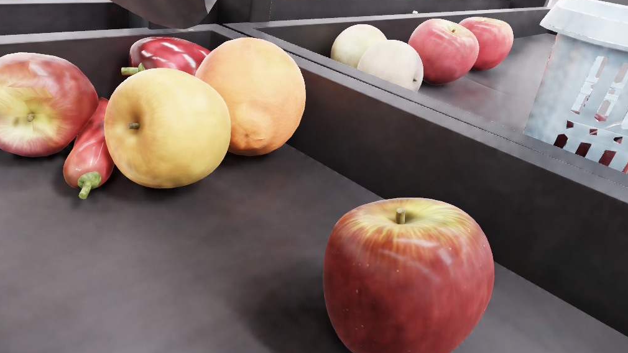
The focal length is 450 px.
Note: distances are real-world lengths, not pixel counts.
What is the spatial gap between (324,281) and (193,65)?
27.2cm

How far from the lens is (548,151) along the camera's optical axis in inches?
12.93

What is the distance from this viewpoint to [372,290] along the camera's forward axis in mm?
180

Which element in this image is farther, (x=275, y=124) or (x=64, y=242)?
(x=275, y=124)

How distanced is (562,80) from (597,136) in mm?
50

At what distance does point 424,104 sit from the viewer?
1.234 feet

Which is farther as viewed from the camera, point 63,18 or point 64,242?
point 63,18

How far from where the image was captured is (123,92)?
28.4 cm

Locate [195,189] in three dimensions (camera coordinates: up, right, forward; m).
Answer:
(-0.010, -0.089, 0.333)

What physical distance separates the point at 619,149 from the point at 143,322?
353mm

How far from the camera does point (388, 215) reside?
210 millimetres

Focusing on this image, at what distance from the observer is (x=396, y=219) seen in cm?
20.4

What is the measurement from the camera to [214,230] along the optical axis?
0.966ft

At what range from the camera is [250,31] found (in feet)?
1.664

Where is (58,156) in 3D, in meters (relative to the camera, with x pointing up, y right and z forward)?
(0.015, -0.200, 0.340)

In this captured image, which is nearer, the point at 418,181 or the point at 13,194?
the point at 13,194

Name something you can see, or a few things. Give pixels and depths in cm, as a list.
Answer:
- red fruit (15,99): 28.7 cm
- yellow round fruit (189,138): 27.4 cm
